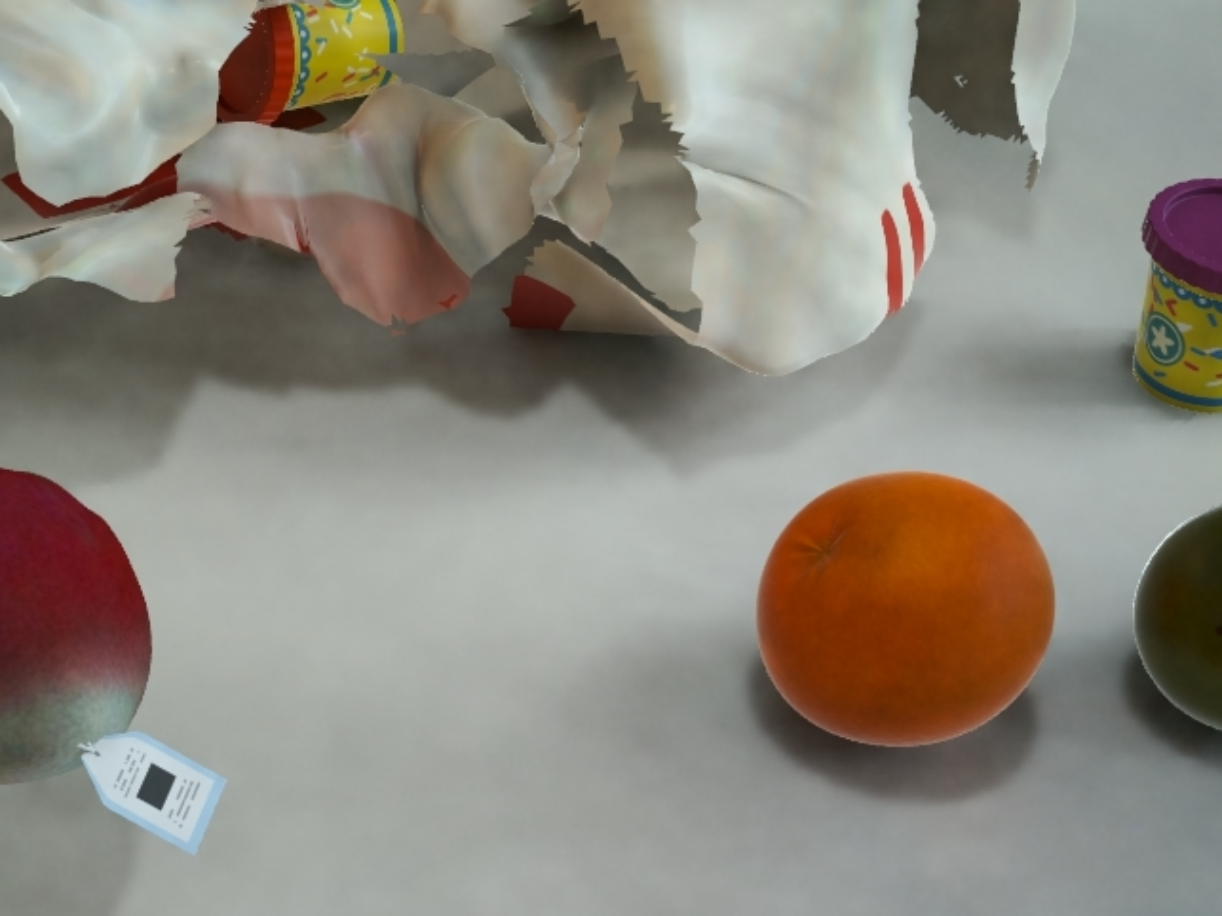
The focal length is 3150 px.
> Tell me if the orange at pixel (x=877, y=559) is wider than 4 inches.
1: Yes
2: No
2
